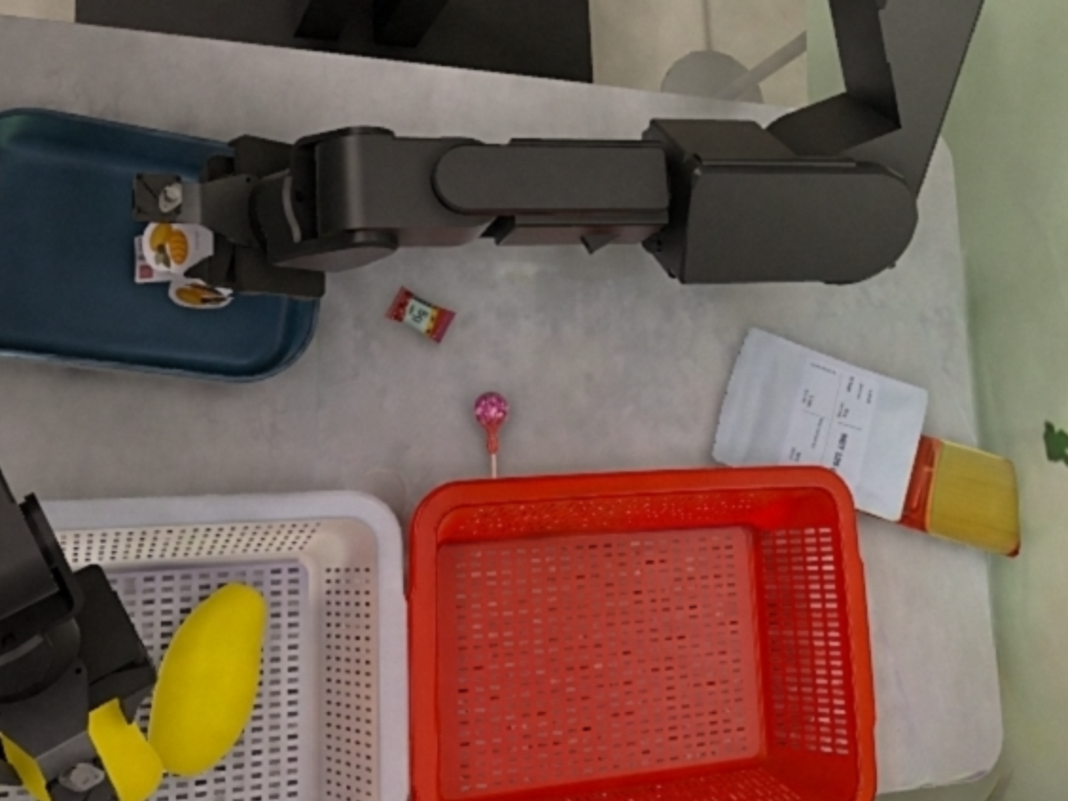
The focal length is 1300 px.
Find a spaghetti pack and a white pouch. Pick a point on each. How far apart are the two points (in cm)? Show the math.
Spaghetti pack: pixel (961, 474), depth ≈ 116.4 cm
White pouch: pixel (877, 447), depth ≈ 112.8 cm
Difference in the image plane ≈ 8.5 cm
Depth difference = 116.4 - 112.8 = 3.6 cm
Straight-line distance = √(difference in the image plane² + depth difference²) = √(8.5² + 3.6²) = 9.2 cm
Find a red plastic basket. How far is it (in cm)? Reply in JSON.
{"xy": [822, 491], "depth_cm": 101.0}
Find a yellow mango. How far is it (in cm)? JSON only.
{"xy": [220, 667], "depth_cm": 84.6}
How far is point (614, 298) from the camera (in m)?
1.082
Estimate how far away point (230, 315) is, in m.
0.946
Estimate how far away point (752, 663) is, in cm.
106.2
